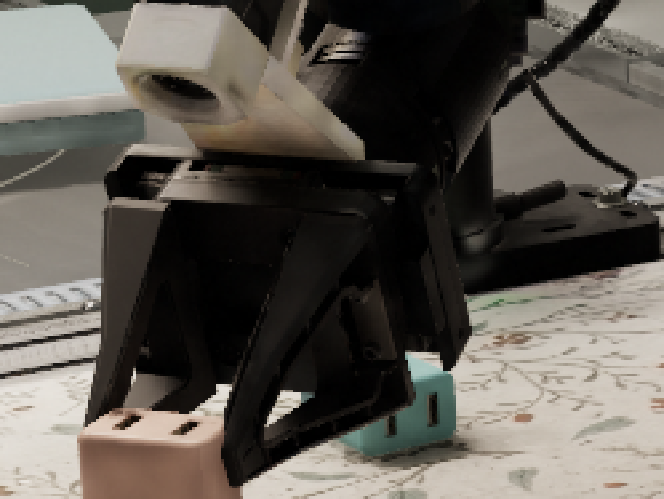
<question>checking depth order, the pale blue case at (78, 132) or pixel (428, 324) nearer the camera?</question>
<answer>pixel (428, 324)</answer>
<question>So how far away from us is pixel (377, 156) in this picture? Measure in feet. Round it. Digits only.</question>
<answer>4</answer>
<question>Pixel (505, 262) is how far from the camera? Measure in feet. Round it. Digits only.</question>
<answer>6</answer>
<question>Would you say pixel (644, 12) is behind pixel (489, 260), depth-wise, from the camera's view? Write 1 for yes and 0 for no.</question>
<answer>1</answer>
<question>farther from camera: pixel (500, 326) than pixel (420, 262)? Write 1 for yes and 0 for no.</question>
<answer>1</answer>
